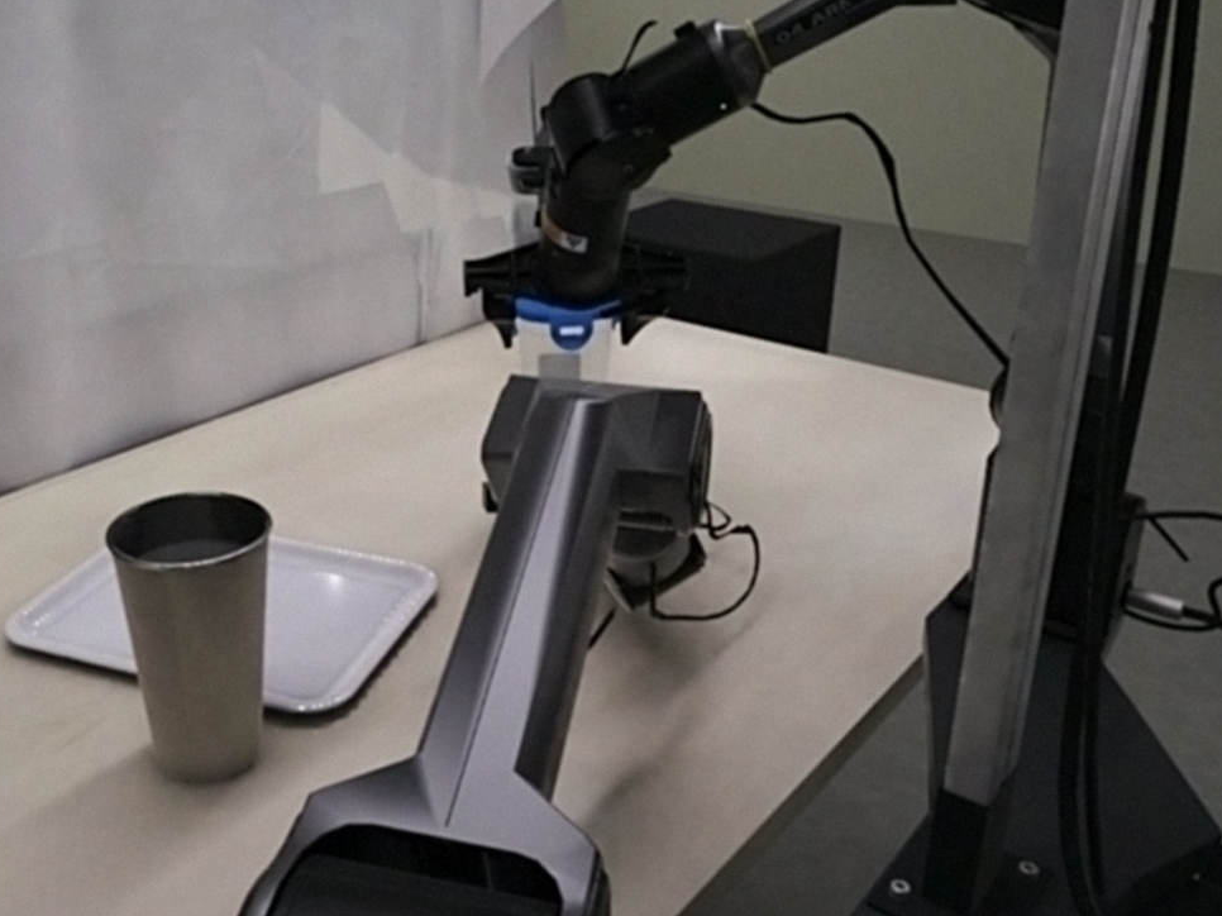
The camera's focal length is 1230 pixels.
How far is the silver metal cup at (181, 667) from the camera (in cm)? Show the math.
Real size ≈ 16.0 cm
Edges: (176, 776), (191, 492)
Size in pixels = √((191 - 176)² + (776 - 492)²) = 284 px
Depth = focal length · real size / size in pixels = 1230 · 16.0 / 284 = 69.3 cm
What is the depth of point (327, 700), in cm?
74.9
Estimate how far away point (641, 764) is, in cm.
71.0
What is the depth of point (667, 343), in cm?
142.2
